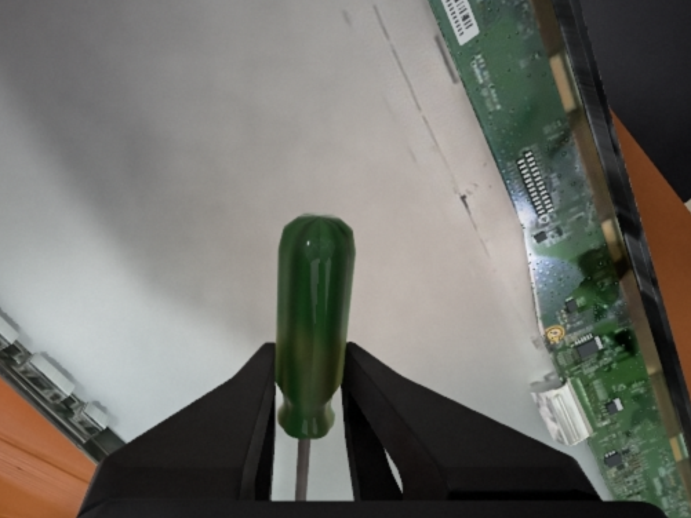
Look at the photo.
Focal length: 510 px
[INFO] gripper centering move for the green circuit board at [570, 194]: 8.9 cm right, then 3.1 cm up.
[INFO] TCP approach offset of the green circuit board: 5.3 cm.
